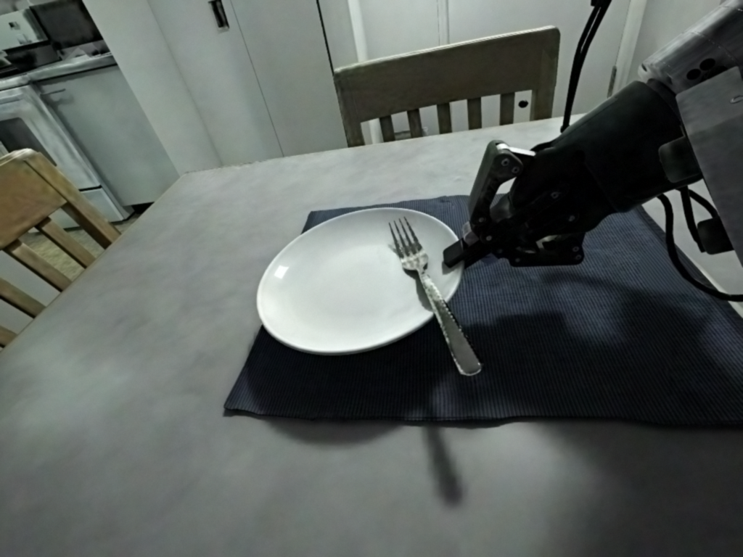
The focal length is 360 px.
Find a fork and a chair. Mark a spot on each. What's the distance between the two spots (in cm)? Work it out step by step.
Fork: pixel (451, 328), depth ≈ 25.5 cm
Chair: pixel (362, 80), depth ≈ 71.1 cm
Difference in the image plane ≈ 42.8 cm
Depth difference = 71.1 - 25.5 = 45.6 cm
Total distance = √(difference in the image plane² + depth difference²) = √(42.8² + 45.6²) = 62.5 cm
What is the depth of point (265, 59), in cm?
173.3
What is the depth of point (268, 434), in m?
0.294
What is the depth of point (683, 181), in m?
0.223
